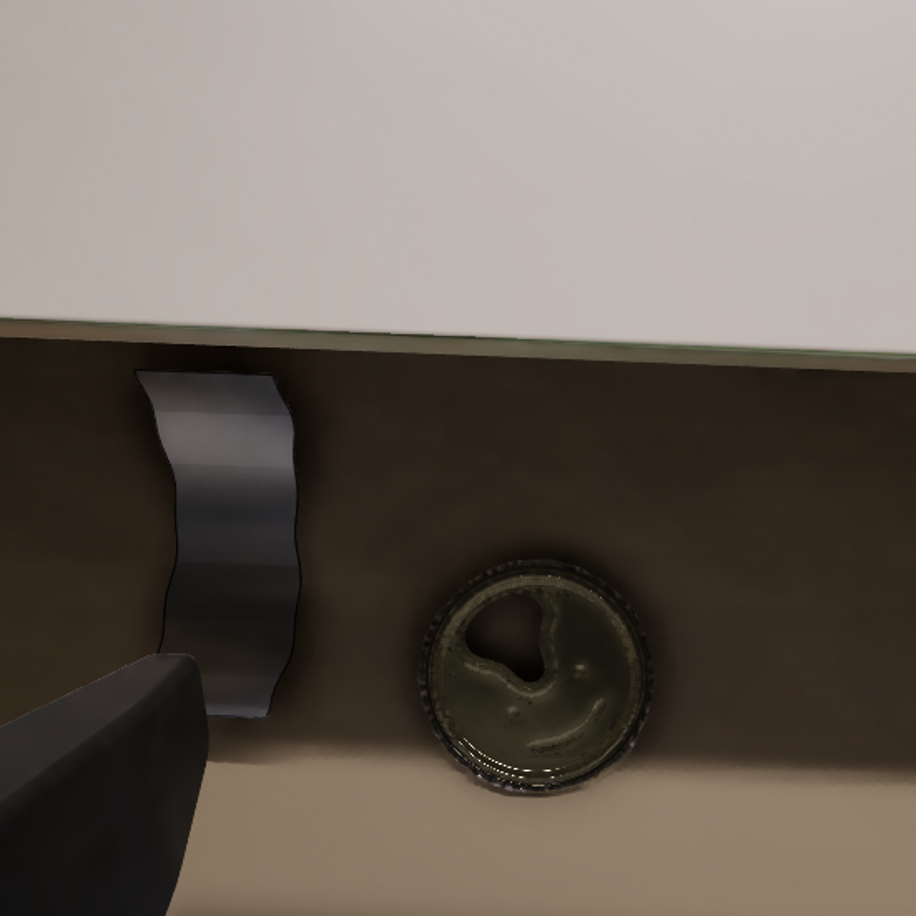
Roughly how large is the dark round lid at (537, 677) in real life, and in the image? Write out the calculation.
Physical size ~ 5.4 cm
Edge pixels: (455, 759), (620, 595)
Size in the image = sqrt((620 - 455)**2 + (759 - 595)**2) = 233 px
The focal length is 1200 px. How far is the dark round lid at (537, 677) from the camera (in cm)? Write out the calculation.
Distance from the camera = focal length * physical size / size in the image = 1200 * 5.4 / 233 = 27.8 cm
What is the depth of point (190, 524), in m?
0.276
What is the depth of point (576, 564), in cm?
27.6
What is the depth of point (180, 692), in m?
0.105
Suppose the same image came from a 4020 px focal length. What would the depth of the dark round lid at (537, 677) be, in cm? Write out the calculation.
Distance from the camera = focal length * physical size / size in the image = 4020 * 5.4 / 233 = 93.2 cm
